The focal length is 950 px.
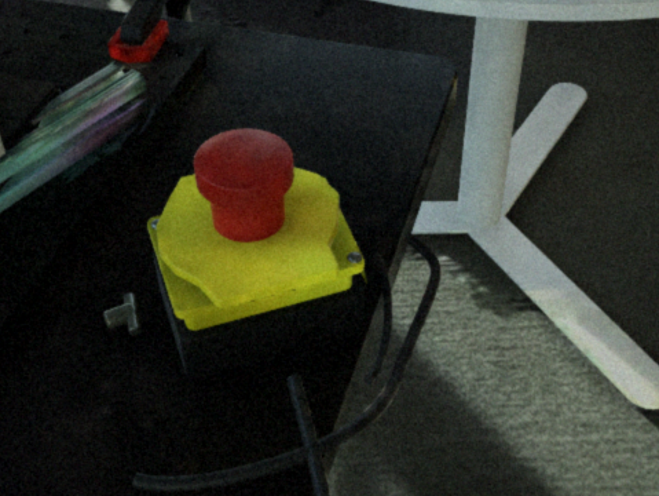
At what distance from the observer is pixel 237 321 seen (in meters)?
0.388

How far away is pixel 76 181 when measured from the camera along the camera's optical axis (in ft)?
1.571

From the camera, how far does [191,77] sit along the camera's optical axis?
0.560 m

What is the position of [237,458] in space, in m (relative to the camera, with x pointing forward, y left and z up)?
(0.371, 0.036, -0.083)

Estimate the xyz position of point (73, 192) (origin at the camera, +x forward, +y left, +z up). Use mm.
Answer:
(473, 128, 28)

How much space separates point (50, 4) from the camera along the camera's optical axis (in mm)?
635

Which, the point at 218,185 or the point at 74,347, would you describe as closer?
the point at 218,185

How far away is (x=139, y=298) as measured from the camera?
43.6 centimetres

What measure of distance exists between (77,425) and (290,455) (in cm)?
9.0

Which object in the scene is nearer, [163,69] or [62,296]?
[62,296]

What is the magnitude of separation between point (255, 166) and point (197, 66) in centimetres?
22.3

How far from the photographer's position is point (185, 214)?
39.4cm

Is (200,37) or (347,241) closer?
(347,241)

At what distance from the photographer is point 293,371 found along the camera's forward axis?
0.403 m

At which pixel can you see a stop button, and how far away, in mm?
(253, 232), 377 mm

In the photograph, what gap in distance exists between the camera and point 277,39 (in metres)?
0.599

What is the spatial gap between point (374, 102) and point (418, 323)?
149 mm

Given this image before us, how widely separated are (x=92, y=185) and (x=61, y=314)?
7.8 cm
